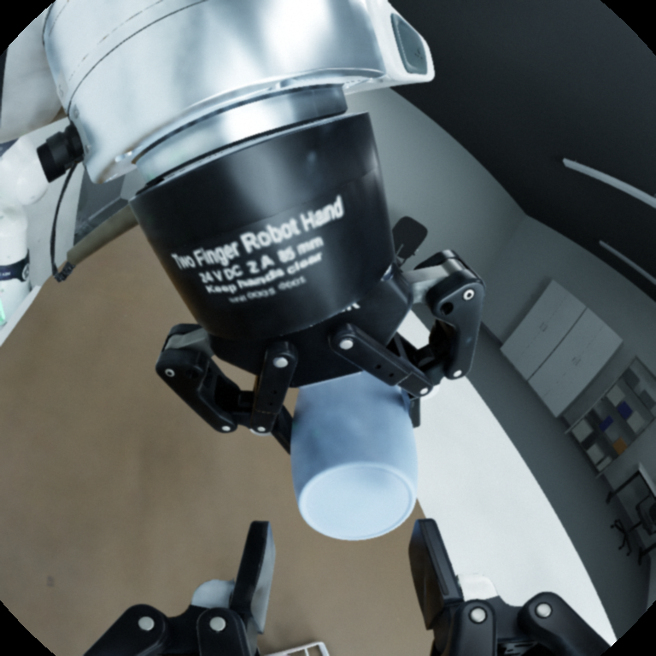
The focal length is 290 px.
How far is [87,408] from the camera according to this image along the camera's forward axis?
12.60 inches

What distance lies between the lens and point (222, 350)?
0.362 feet

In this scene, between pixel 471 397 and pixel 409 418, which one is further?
pixel 471 397

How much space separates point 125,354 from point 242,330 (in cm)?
49.5

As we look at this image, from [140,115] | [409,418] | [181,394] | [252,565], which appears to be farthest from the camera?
[409,418]

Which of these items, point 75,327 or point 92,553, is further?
point 75,327

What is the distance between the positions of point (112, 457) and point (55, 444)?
88 mm

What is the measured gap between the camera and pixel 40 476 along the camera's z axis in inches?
8.10

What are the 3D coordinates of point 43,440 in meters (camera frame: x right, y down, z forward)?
(-0.382, 0.151, 0.240)

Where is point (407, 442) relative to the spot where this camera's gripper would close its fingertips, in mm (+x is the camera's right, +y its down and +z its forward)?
(31, -23, 36)

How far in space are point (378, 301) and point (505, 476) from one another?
882mm

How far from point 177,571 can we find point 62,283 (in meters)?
0.594

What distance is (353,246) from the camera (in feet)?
0.222

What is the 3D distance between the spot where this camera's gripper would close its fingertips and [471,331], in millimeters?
96

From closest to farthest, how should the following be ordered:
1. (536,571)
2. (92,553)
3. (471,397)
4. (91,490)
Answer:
(92,553) → (91,490) → (536,571) → (471,397)

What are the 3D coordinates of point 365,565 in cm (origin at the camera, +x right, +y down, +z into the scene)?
(5.6, 35.7, 33.9)

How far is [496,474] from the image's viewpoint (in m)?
0.667

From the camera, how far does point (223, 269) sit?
61 millimetres

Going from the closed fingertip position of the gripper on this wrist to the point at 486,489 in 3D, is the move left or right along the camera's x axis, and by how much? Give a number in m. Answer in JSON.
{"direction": "right", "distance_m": 0.401}

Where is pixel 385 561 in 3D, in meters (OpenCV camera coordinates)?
(0.091, 0.368, 0.354)

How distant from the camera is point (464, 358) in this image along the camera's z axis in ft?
0.412

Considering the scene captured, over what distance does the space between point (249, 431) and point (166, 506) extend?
19.5 cm

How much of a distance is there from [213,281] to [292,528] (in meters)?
0.413

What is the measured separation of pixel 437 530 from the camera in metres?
0.077

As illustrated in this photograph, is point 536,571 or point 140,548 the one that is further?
point 536,571

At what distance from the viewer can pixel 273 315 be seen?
6.9 cm

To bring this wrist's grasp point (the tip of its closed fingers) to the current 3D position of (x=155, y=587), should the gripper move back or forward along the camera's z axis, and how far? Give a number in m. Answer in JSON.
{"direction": "forward", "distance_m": 0.106}
